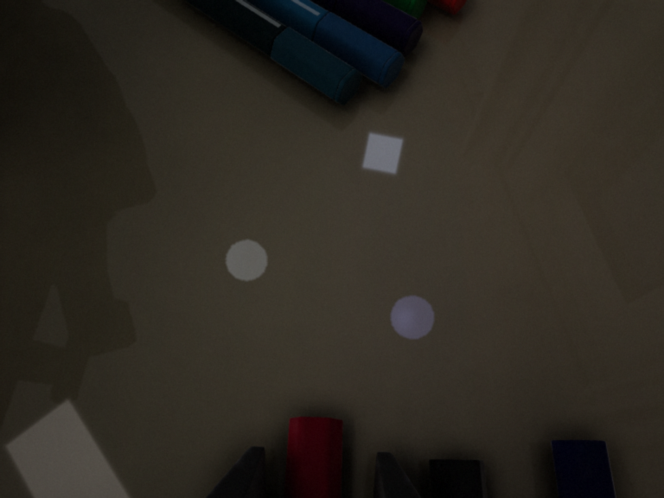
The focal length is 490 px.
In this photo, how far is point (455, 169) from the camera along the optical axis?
139 millimetres

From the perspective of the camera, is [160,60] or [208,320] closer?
[208,320]

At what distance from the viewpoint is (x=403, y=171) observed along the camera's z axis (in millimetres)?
139

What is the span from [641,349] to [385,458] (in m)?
0.070

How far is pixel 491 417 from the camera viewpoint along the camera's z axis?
0.113m

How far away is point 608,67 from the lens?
0.154 m

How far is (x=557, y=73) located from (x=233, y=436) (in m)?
0.140

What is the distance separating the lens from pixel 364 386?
0.116 meters

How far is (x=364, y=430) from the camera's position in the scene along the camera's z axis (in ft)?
0.366

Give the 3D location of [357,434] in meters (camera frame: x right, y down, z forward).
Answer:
(0.006, 0.042, 0.111)

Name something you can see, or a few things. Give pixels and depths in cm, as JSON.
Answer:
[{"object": "red marker cap", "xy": [307, 469], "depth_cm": 9.8}, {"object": "dark teal marker cap", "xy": [314, 67], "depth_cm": 14.0}]

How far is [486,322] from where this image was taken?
122 millimetres

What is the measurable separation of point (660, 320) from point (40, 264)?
157mm

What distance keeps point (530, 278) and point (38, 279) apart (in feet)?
0.411

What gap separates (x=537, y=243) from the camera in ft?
0.427

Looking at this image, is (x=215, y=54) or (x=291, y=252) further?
(x=215, y=54)

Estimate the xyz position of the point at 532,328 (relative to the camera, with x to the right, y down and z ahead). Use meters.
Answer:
(0.049, 0.019, 0.121)

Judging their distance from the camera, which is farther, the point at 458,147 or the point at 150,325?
the point at 458,147
